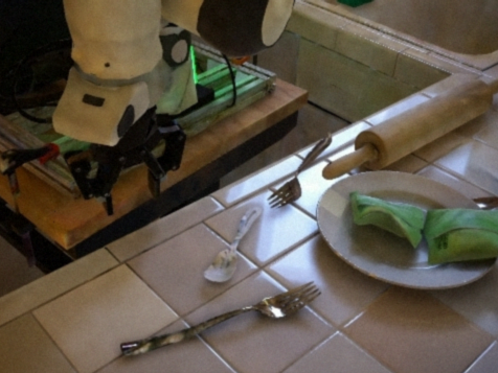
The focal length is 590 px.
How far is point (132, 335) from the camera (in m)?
0.577
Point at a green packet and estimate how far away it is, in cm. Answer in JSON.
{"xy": [466, 239], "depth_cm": 65.6}
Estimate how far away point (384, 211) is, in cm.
66.8
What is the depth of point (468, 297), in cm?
63.7
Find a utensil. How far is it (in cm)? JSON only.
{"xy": [315, 152], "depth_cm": 83.9}
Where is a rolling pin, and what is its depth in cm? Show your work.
Location: (463, 100)
Endpoints: (406, 109), (424, 145)
Size in the image = √((424 − 406)² + (145 − 109)²) = 40 px
True size ≈ 5.7 cm
Distance = focal length × true size / size in the image = 590 × 5.7 / 40 = 84.1 cm
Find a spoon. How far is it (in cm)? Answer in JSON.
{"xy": [223, 260], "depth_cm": 66.2}
